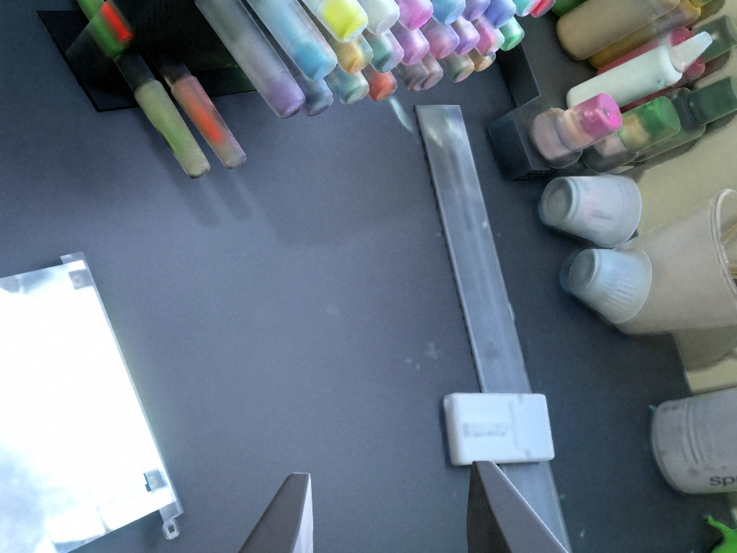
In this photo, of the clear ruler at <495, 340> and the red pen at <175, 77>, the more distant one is the clear ruler.
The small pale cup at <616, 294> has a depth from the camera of 19.3 inches.
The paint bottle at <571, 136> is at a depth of 19.0 inches.
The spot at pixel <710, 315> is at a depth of 19.3 inches.
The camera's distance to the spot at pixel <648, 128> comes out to 19.7 inches.
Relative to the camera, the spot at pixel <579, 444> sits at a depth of 18.6 inches.
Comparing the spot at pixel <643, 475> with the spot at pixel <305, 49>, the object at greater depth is the spot at pixel <643, 475>.
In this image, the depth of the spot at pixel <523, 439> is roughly 16.4 inches.
